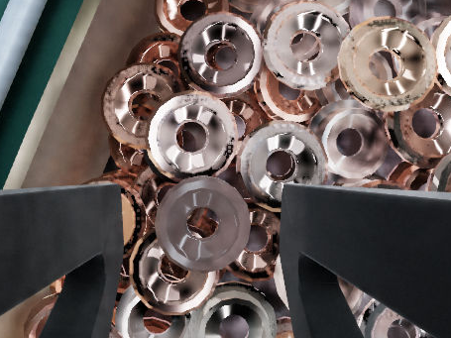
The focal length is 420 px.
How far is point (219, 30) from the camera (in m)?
0.10
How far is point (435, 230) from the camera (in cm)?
2.9
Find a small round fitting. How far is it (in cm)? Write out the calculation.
Location: (223, 198)
Endpoints: (177, 264), (228, 183)
Span in pixels = sqrt((228 - 177)**2 + (264 - 183)**2) = 96 px
Physical span ~ 2.1 cm
Distance = focal length * physical span / span in pixels = 420 * 2.1 / 96 = 9.2 cm
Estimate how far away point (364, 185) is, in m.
0.10
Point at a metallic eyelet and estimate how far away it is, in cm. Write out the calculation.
Location: (387, 31)
Endpoints: (348, 34), (427, 94)
Span in pixels = sqrt((427 - 348)**2 + (94 - 34)**2) = 99 px
Physical span ~ 2.1 cm
Distance = focal length * physical span / span in pixels = 420 * 2.1 / 99 = 8.9 cm
